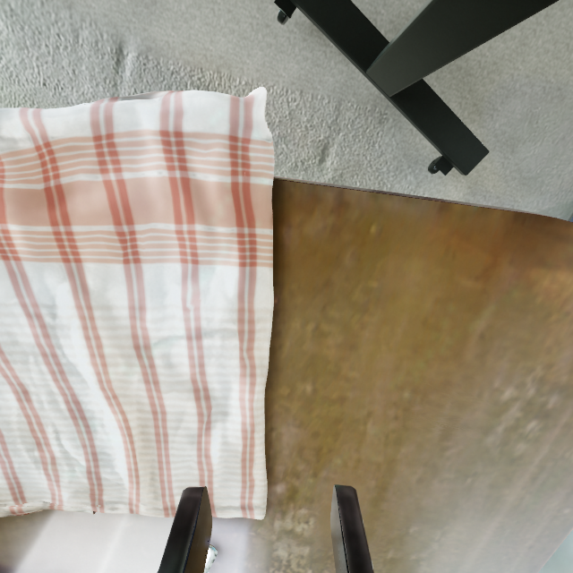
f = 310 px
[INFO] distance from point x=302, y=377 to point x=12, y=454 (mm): 200
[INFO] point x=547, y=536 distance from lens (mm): 251
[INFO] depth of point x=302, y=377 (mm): 187
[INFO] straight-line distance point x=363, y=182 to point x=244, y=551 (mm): 872
